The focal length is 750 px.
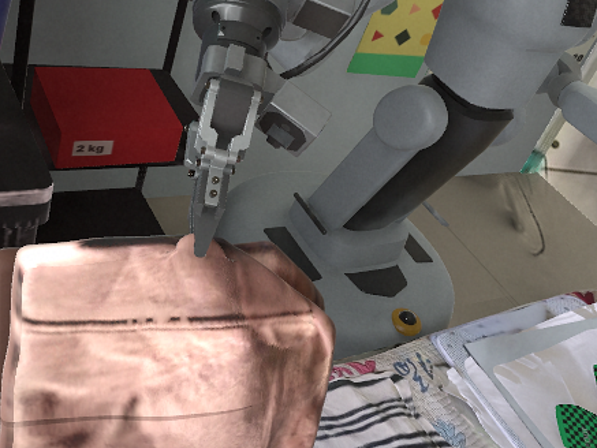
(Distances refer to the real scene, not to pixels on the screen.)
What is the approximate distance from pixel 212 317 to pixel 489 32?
2.866 feet

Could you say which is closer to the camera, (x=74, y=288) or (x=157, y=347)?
(x=74, y=288)

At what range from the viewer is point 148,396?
0.542 m

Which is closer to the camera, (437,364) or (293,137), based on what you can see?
(293,137)

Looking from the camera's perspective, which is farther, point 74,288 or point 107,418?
point 107,418

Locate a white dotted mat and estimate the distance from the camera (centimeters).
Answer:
(559, 306), 151.6 centimeters

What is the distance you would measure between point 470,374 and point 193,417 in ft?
2.655

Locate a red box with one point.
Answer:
[137, 114]

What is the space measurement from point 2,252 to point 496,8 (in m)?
0.936

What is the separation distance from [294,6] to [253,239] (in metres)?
1.080

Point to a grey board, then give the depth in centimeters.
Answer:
(541, 340), 139.6 centimeters

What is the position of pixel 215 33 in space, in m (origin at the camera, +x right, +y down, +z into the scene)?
(-0.062, -0.143, 0.564)

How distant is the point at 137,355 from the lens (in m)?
0.536

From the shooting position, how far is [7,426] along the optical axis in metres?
0.526

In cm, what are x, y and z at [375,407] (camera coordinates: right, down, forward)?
(11.4, 27.4, 111.9)

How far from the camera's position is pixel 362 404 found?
111.6 cm

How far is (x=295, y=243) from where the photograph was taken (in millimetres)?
1681

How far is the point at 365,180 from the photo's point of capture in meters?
1.525

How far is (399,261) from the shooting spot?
175.0cm

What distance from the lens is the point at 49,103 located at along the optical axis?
1341 mm
